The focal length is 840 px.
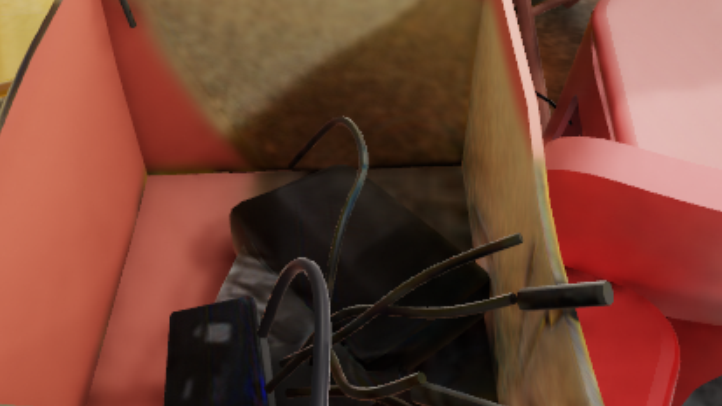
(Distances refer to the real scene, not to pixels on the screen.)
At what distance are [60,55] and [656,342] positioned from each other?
0.356 m

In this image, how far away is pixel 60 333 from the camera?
418 mm

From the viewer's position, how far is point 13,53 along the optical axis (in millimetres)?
607

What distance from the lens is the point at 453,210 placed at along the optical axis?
1.759 ft

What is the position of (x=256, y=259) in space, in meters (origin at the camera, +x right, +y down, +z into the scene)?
(-0.060, 0.032, 0.478)

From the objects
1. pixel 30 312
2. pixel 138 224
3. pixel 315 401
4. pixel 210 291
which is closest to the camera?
pixel 315 401

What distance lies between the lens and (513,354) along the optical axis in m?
0.389

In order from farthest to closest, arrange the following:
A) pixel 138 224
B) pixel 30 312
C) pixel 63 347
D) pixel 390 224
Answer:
pixel 138 224 > pixel 390 224 > pixel 63 347 > pixel 30 312

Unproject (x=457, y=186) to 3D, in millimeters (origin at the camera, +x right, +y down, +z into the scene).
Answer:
(62, -11, 550)

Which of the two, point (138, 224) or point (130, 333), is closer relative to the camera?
point (130, 333)

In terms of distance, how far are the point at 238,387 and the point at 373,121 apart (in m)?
0.216

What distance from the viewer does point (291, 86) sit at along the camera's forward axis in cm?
51.2

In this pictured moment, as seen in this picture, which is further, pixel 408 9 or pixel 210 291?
pixel 210 291

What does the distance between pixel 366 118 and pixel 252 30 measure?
0.093m

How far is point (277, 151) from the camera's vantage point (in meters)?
0.554

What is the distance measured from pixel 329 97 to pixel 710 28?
1.519 ft

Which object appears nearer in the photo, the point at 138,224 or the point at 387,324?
the point at 387,324

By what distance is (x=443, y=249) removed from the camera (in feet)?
1.505

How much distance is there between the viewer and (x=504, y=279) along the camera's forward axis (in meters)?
0.406

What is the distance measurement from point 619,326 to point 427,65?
0.186 m

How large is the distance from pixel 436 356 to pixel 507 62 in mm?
168

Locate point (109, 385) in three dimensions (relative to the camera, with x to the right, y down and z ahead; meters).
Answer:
(-0.137, 0.100, 0.460)

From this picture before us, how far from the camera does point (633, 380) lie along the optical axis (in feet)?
1.523
